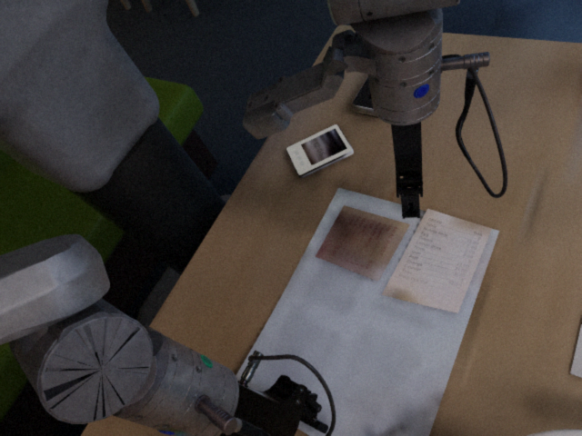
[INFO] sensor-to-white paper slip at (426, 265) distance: 18.9 inches
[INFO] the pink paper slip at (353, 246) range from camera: 20.4 inches
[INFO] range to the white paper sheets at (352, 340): 18.3 inches
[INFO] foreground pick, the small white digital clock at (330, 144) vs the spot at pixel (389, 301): The spot at pixel (389, 301)
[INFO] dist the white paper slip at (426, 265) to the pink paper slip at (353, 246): 3.6 inches
